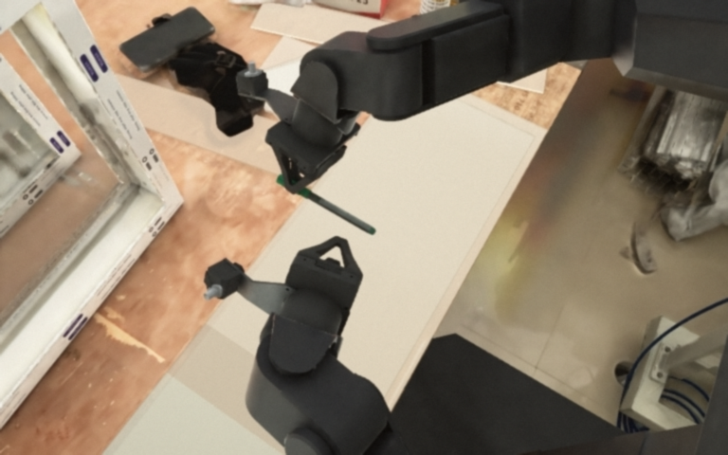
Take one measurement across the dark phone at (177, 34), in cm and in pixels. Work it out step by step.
True size ≈ 14.1 cm
Opposite edges: (129, 60), (206, 19)
Apparent size = sqrt((206 - 129)^2 + (60 - 19)^2) = 87 px
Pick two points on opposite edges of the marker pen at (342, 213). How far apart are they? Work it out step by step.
True size ≈ 9.5 cm
Opposite edges: (308, 194), (375, 232)
Apparent size = sqrt((375 - 308)^2 + (232 - 194)^2) = 77 px
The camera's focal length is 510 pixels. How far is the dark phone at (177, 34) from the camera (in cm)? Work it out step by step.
Depth = focal length * true size / apparent size = 510 * 14.1 / 87 = 82.7 cm
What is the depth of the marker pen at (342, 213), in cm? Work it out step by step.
Depth = focal length * true size / apparent size = 510 * 9.5 / 77 = 62.9 cm
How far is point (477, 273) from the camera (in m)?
1.664
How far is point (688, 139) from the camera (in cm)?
167.6
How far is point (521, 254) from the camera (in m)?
1.701
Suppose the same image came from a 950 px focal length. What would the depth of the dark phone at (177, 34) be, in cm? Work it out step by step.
Depth = focal length * true size / apparent size = 950 * 14.1 / 87 = 154.0 cm
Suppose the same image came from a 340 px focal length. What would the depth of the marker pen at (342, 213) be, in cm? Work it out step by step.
Depth = focal length * true size / apparent size = 340 * 9.5 / 77 = 41.9 cm
